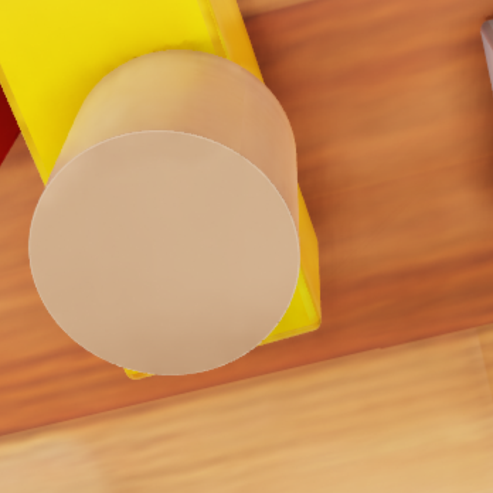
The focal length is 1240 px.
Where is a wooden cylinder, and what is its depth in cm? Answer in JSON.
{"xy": [150, 221], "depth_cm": 12.9}
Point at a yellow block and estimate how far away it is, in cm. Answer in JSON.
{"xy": [91, 10], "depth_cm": 15.0}
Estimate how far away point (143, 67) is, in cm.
14.6
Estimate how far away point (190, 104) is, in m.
0.133
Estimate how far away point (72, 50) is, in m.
0.152
